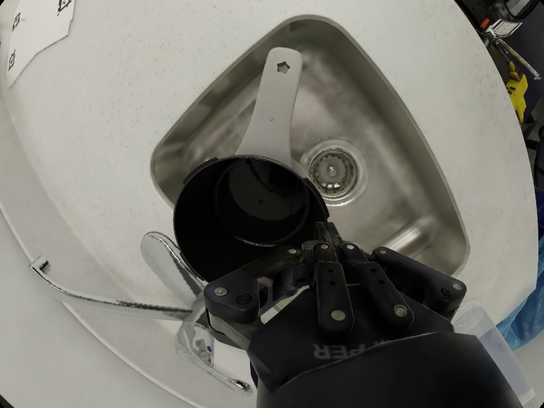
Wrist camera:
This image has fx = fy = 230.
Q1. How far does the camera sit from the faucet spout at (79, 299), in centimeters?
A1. Approx. 16.8 centimeters.

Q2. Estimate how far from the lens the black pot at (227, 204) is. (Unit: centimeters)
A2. Approx. 23.3 centimeters.

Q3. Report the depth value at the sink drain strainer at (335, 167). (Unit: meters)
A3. Approx. 0.395 meters.

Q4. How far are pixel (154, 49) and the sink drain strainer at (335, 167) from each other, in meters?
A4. Approx. 0.331 meters.

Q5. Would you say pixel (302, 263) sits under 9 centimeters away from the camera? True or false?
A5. False.

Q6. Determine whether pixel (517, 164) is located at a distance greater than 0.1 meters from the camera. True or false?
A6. True.

